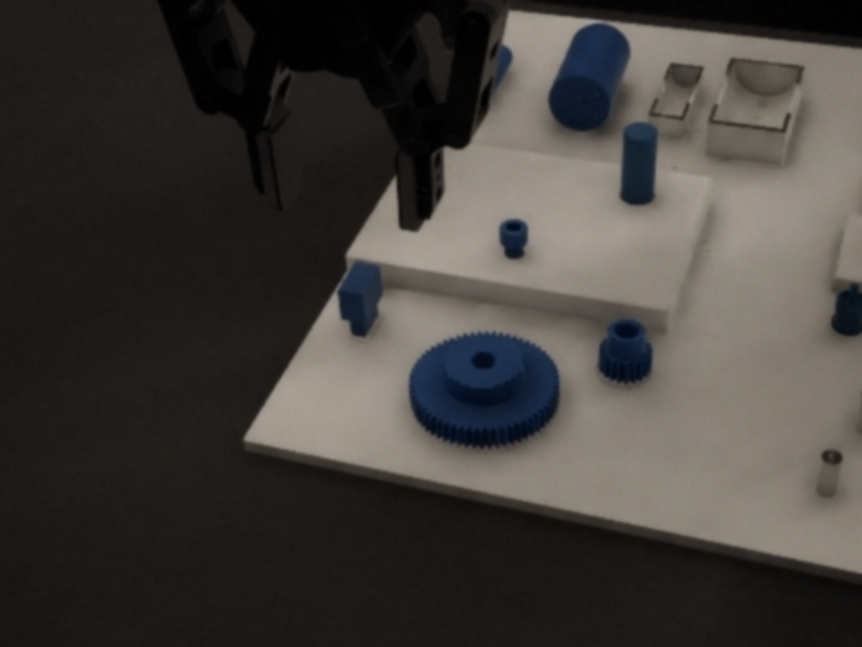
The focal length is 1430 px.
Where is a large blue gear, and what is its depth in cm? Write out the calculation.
Pixel: (492, 369)
Edge pixels: (409, 389), (560, 389)
Size in the image = 560 − 409 = 151 px
Physical size ≈ 6.2 cm
Distance from the camera = focal length × physical size ÷ size in the image = 1430 × 6.2 ÷ 151 = 58.7 cm
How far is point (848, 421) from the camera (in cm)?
57.9
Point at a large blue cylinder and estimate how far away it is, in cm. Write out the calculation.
Pixel: (579, 108)
Edge pixels: (560, 65), (617, 88)
Size in the image = √((617 − 560)² + (88 − 65)²) = 61 px
Physical size ≈ 3.2 cm
Distance from the camera = focal length × physical size ÷ size in the image = 1430 × 3.2 ÷ 61 = 75.0 cm
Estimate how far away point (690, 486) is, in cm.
55.7
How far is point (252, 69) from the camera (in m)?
0.55
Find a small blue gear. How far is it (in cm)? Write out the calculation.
Pixel: (633, 354)
Edge pixels: (624, 319), (624, 382)
Size in the image = 382 − 319 = 63 px
Physical size ≈ 2.6 cm
Distance from the camera = focal length × physical size ÷ size in the image = 1430 × 2.6 ÷ 63 = 59.0 cm
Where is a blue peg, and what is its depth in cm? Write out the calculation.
Pixel: (640, 175)
Edge pixels: (636, 204), (641, 122)
Size in the image = √((641 − 636)² + (204 − 122)²) = 82 px
Physical size ≈ 3.9 cm
Distance from the camera = focal length × physical size ÷ size in the image = 1430 × 3.9 ÷ 82 = 68.0 cm
